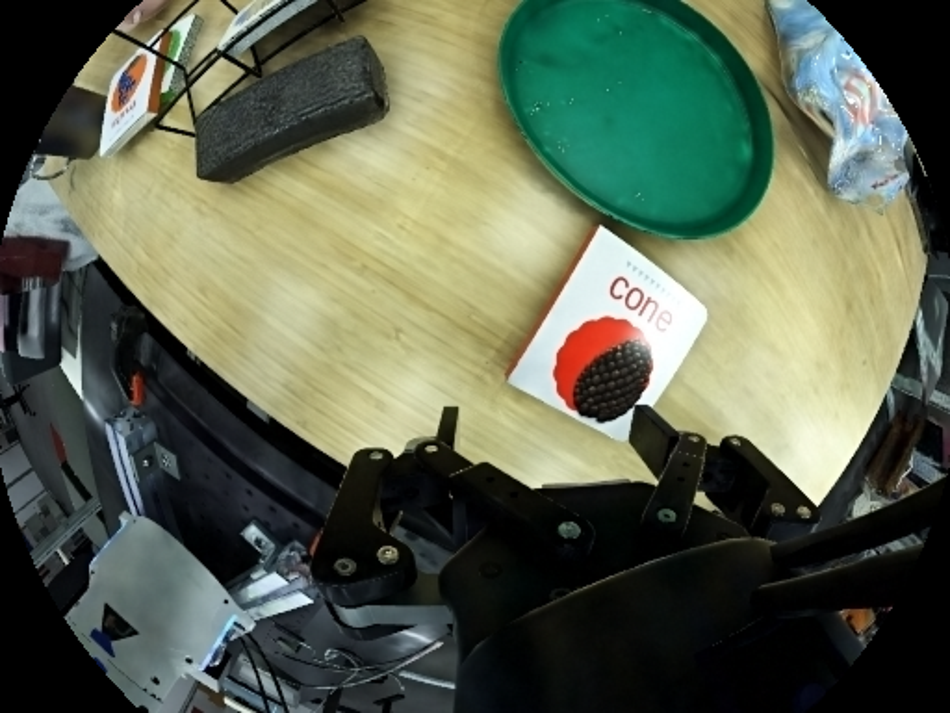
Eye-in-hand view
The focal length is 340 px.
> The green plate at x=594, y=86, left or right of the fingertips, and how much?
Right 32 mm.
> how far to strafe and how far to raise or lower to aim at pixel x=325, y=236
Left 124 mm, then up 94 mm.
> Measure the sideways offset of pixel x=505, y=405 from the jaws.
Left 18 mm.
> Is moving up or moving down in the wrist cam view what aims the gripper at the green plate at x=594, y=86?
Up.
> If the end effector wanted to touch pixel x=678, y=73, how should it shift along each of its own axes?
Right 94 mm, then up 213 mm, then forward 23 mm.
> how far till the fingertips are even with the green plate at x=594, y=86
~23 mm.
